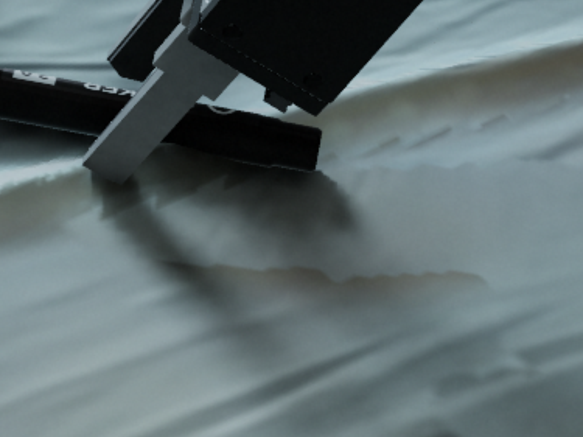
What depth does the camera see the black marker pen @ (30, 103) at? Reply in plain English. -> The black marker pen @ (30, 103) is at a depth of 1.36 metres.
What's the distance from my viewpoint to pixel (367, 241)? Reply in plain English. -> The camera is separated from pixel (367, 241) by 1.35 metres.
Estimate depth: pixel (146, 136). Reply in plain English. -> From the viewpoint of this photo, pixel (146, 136) is 1.34 metres away.
Checking: how far is pixel (496, 234) from my camera right now? Reply in plain English. -> Pixel (496, 234) has a depth from the camera of 1.36 metres.
What is the true 3D distance from the black marker pen @ (30, 103) to pixel (487, 230)? Reply in plain English. -> The 3D distance between the black marker pen @ (30, 103) and pixel (487, 230) comes to 0.14 metres.
